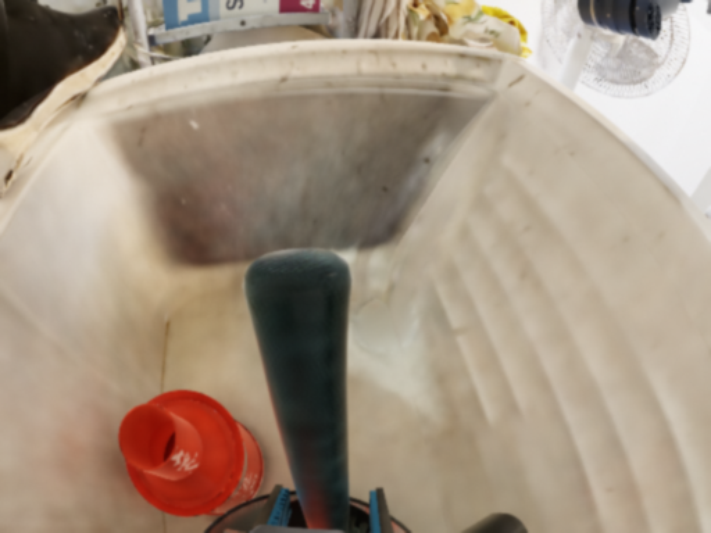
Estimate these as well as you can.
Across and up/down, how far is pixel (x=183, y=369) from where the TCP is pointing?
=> left by 17.6 cm, up by 2.3 cm
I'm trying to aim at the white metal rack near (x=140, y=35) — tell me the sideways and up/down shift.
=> left by 21.7 cm, up by 37.6 cm
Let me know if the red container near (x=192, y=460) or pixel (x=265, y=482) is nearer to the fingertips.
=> the red container near (x=192, y=460)
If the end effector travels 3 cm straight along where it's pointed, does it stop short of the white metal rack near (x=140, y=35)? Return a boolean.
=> true
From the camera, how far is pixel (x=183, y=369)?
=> 33.0 cm
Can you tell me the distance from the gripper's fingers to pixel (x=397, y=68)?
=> 33.6 cm
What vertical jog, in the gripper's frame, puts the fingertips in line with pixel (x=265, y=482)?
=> down by 7.3 cm
